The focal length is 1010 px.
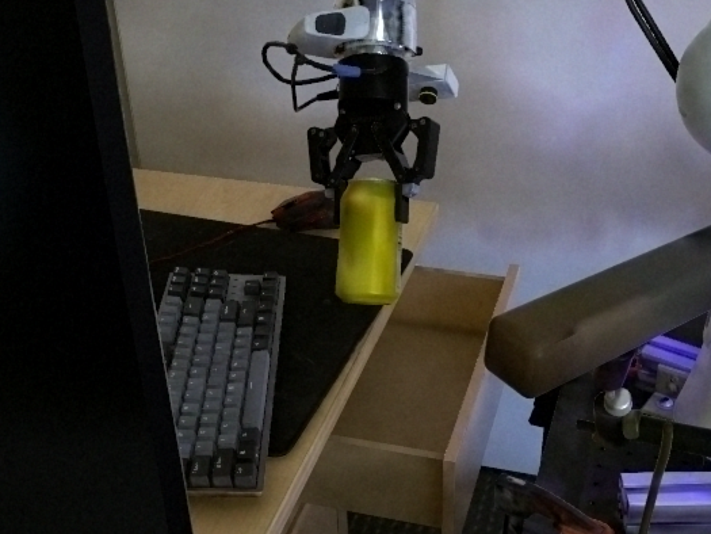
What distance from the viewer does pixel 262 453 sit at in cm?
90.6

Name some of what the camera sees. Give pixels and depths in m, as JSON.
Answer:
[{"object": "yellow green drink can", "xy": [377, 251], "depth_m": 1.008}]

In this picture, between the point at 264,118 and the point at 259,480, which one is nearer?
the point at 259,480

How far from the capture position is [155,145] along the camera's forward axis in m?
1.86

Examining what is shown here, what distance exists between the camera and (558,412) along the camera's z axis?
101.4 cm

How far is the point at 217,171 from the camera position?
1.85 m

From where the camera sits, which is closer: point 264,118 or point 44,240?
point 44,240

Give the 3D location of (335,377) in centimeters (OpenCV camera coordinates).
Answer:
(-2.1, 11.3, 102.7)

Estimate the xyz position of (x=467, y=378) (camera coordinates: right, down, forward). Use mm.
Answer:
(144, 143, 1279)

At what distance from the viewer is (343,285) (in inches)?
39.92

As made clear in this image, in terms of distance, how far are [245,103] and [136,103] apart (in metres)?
0.21

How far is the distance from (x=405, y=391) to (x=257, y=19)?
0.73 m

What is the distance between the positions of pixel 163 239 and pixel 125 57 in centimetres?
61.9

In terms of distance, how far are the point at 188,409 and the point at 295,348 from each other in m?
0.17

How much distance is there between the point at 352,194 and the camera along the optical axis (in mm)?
1017

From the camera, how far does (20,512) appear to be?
1.657ft

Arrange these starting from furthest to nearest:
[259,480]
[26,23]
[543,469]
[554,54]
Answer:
[554,54] → [543,469] → [259,480] → [26,23]

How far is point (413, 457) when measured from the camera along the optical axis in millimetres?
1029
